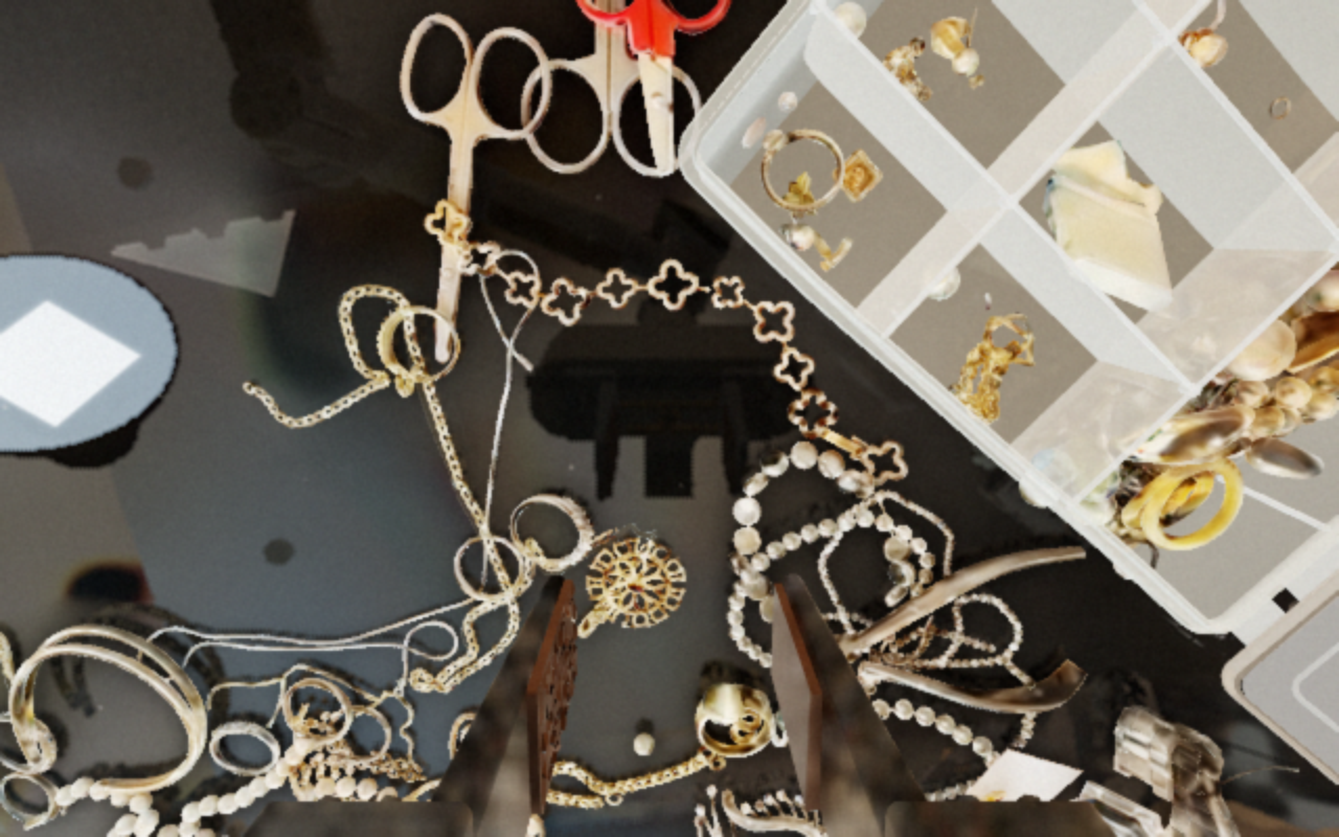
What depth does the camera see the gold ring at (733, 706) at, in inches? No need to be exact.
9 inches.
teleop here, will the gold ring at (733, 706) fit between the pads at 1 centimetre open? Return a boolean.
False
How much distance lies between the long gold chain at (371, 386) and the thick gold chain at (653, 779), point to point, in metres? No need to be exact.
0.17 metres.
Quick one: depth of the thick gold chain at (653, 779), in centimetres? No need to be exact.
25 centimetres.
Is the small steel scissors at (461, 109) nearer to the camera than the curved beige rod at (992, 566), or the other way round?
The small steel scissors.
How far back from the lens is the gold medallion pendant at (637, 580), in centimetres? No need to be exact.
23 centimetres.
